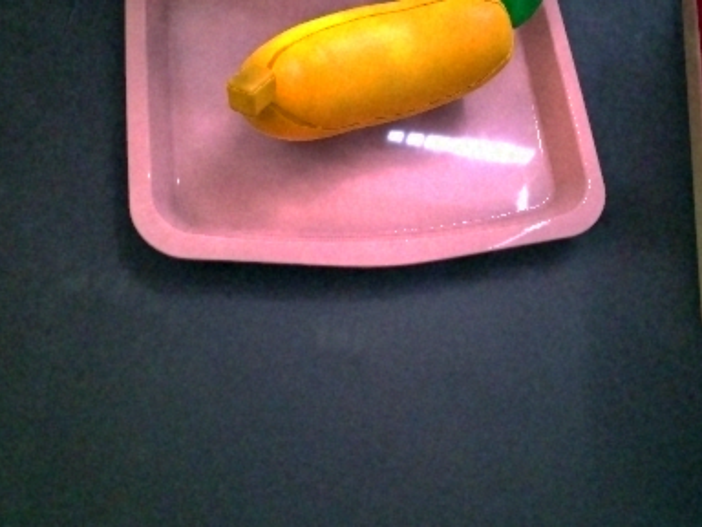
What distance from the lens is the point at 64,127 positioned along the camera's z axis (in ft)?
0.680

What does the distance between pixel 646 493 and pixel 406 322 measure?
0.277ft

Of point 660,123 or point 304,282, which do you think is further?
point 660,123

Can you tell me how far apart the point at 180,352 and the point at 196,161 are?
6.1cm

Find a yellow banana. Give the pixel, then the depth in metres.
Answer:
(454, 37), 0.193 metres

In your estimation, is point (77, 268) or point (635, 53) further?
point (635, 53)

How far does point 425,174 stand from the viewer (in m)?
0.216

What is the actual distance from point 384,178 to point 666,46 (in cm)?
13.1

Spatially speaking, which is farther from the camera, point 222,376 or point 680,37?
point 680,37

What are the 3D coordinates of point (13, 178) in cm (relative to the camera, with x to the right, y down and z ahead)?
(-10.3, -2.6, 19.9)

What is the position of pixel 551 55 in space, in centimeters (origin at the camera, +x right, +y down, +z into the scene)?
(7.0, -7.3, 22.9)

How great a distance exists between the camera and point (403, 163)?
216mm

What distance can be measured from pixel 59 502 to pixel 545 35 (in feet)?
0.698

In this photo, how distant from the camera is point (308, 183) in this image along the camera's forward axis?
0.209 m

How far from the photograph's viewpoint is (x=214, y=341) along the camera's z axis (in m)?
0.189

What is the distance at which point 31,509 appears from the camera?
0.548ft

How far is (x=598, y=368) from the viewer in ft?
0.661

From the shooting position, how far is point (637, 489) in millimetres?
190
